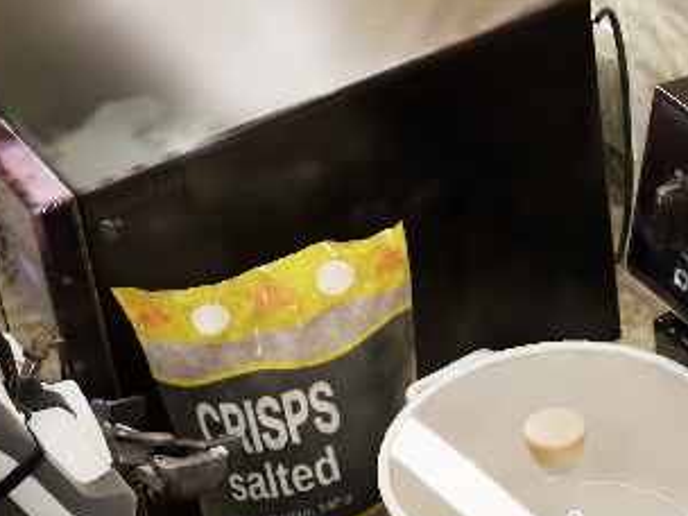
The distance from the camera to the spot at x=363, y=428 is 205 cm.
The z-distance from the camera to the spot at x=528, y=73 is 211 cm.
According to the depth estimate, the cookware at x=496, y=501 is 187 cm from the camera.
